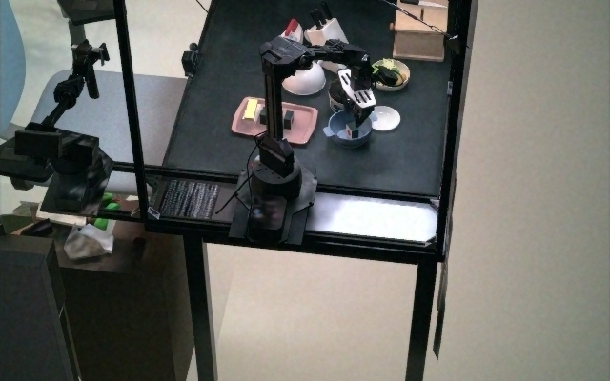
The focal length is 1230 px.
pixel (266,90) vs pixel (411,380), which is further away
Pixel (411,380).

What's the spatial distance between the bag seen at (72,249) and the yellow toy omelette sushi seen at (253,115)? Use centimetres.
~60 cm.

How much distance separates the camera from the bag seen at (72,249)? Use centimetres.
~323 cm.

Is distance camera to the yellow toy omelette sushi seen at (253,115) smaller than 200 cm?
Nope.

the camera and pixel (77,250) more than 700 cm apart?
Nope.

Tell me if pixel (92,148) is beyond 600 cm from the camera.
Nope.

